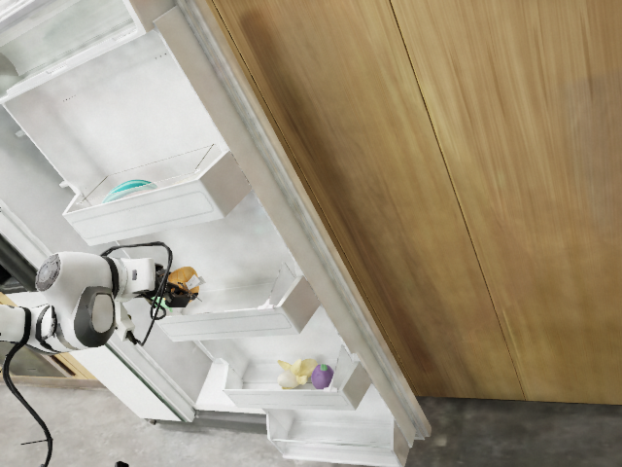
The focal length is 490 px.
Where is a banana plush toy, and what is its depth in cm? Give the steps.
Location: (290, 377)
Opposite edges: (296, 360), (298, 385)
Size in pixels = sqrt((298 - 296)^2 + (385 - 360)^2) = 25 px
True size: about 7.0 cm
Distance from the camera = focal length * true size / size in pixels = 490 * 7.0 / 25 = 137.2 cm
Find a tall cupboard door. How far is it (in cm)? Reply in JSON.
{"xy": [351, 125], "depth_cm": 108.3}
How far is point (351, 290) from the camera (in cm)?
119.3
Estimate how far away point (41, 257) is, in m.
1.58
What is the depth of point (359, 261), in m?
1.38
